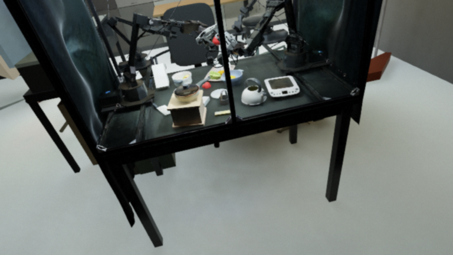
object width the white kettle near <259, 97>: 0.12 m
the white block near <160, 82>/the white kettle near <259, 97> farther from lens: the white block
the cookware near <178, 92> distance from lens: 1.17 m
